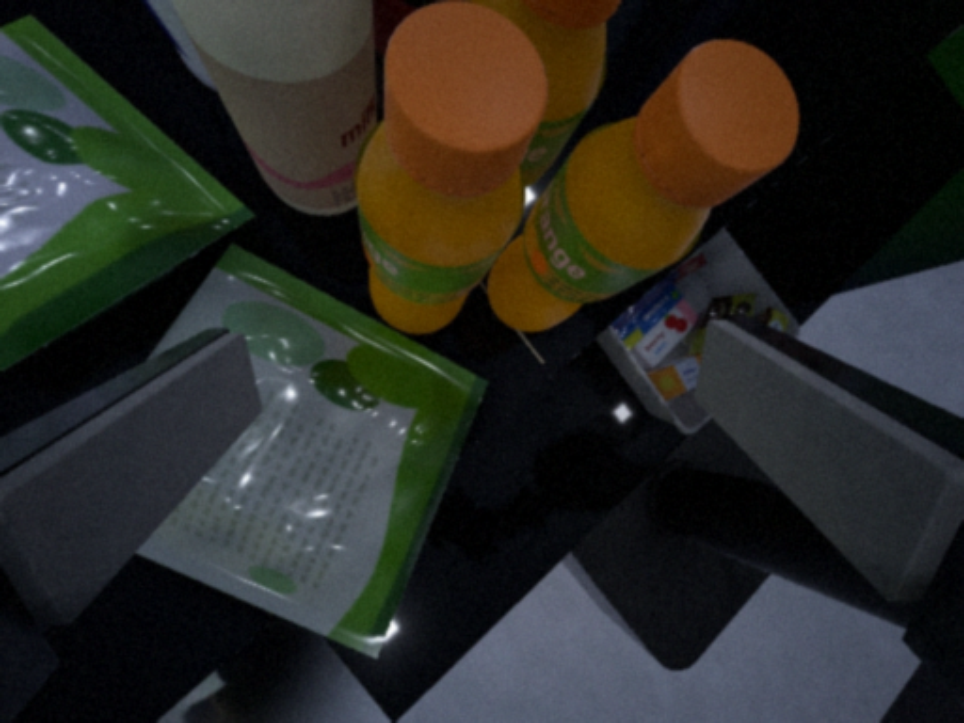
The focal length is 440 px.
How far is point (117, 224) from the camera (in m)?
0.170
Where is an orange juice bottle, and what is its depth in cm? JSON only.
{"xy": [627, 241], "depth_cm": 12.7}
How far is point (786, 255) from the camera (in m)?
0.799
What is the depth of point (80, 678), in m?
0.188
